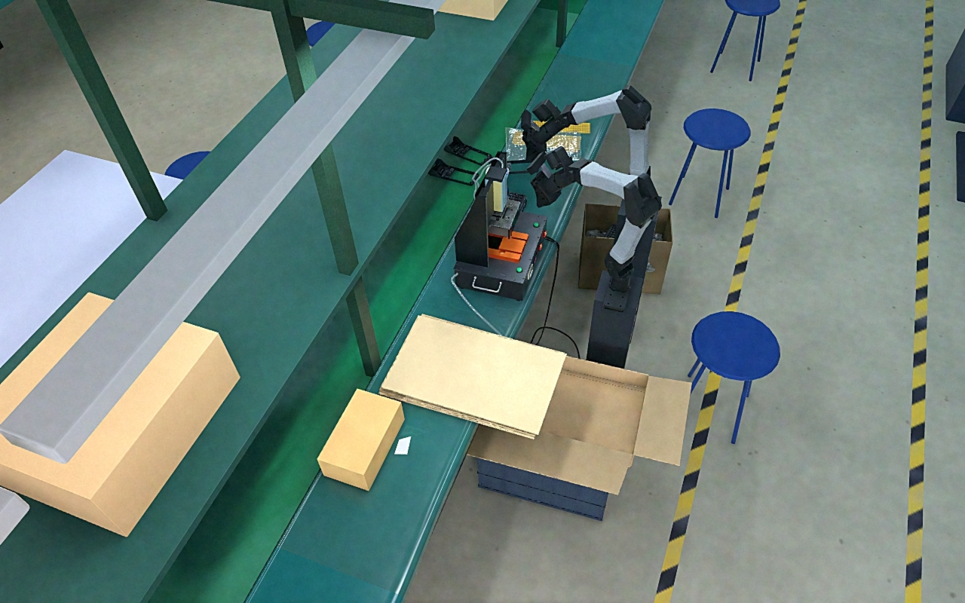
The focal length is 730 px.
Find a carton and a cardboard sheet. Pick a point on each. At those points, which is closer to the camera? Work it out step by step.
Carton: pixel (353, 441), depth ≈ 197.9 cm
Cardboard sheet: pixel (473, 367), depth ≈ 219.8 cm
Compare the depths: 197.9 < 219.8
Closer: carton
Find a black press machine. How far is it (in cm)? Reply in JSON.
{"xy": [482, 239], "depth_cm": 228.1}
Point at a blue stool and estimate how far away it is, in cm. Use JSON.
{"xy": [745, 351], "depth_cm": 262.2}
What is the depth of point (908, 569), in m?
2.538
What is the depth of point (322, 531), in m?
1.915
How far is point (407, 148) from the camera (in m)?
2.224
